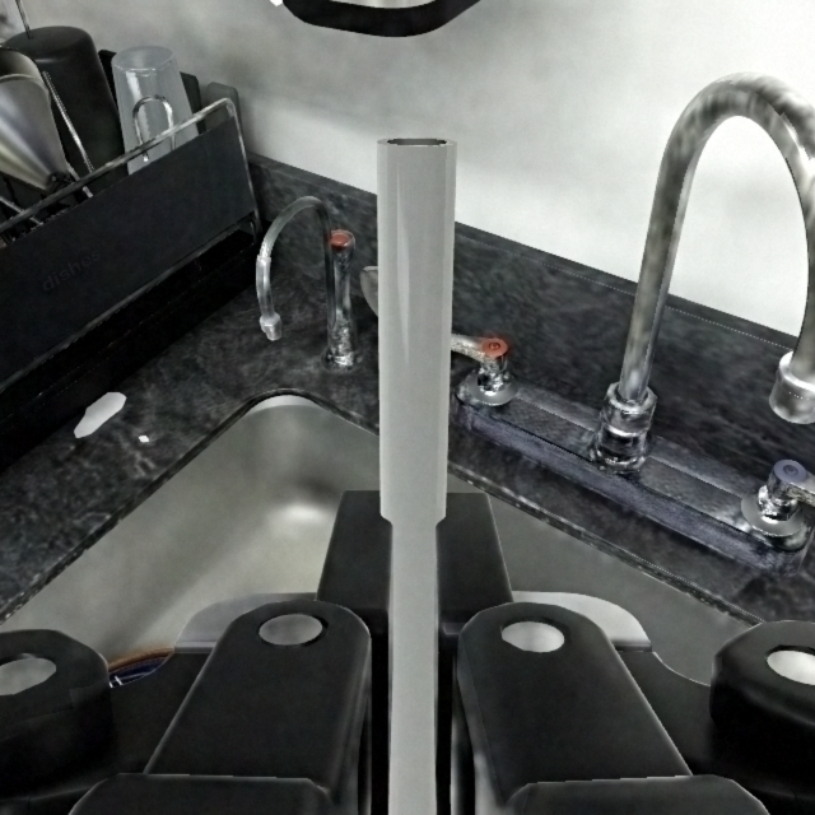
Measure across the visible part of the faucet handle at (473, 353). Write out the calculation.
Actual size ≈ 3.9 cm
Edge pixels: (453, 351), (506, 357)
Apparent size = √((506 - 453)² + (357 - 351)²) = 53 px
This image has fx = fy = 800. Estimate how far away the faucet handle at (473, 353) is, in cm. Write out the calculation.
Depth = focal length · actual size / apparent size = 800 · 3.9 / 53 = 58.9 cm
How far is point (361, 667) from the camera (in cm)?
5.8
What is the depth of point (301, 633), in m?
0.060
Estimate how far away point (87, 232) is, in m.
0.559
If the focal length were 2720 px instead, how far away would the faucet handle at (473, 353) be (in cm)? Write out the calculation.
Depth = focal length · actual size / apparent size = 2720 · 3.9 / 53 = 200.2 cm
